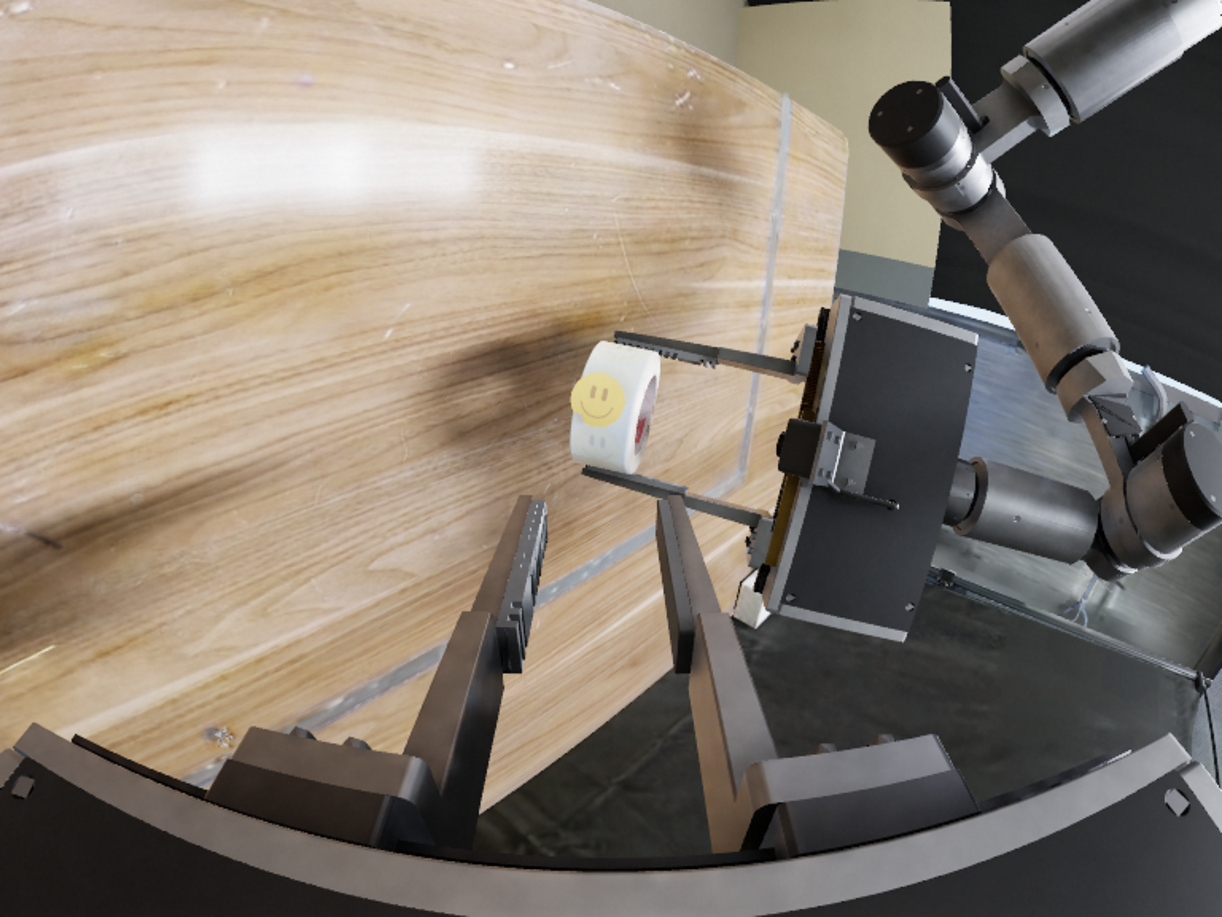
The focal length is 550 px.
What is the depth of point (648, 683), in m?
0.692
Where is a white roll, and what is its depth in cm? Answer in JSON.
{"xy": [637, 366], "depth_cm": 25.8}
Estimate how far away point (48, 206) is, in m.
0.124
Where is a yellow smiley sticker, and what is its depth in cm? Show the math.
Pixel: (600, 408)
Endpoints: (571, 399), (625, 399)
Apparent size = 625 − 571 = 54 px
Actual size ≈ 2.5 cm
Depth = focal length × actual size / apparent size = 550 × 2.5 / 54 = 25.5 cm
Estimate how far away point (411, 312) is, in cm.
28.7
